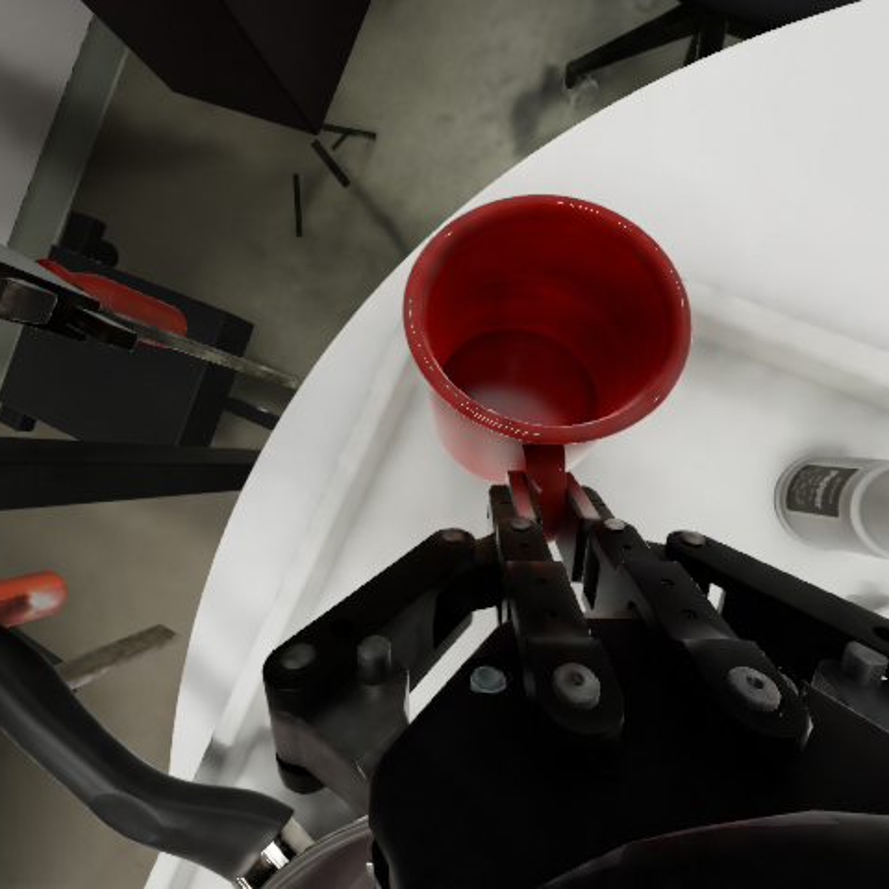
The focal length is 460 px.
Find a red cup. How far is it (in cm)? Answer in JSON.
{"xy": [569, 339], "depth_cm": 22.2}
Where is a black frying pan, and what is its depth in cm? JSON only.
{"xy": [62, 730], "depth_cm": 20.7}
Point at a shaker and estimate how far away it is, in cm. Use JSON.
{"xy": [821, 517], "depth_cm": 19.0}
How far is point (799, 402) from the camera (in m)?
0.224
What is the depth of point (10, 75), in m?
1.036
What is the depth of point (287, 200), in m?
1.109
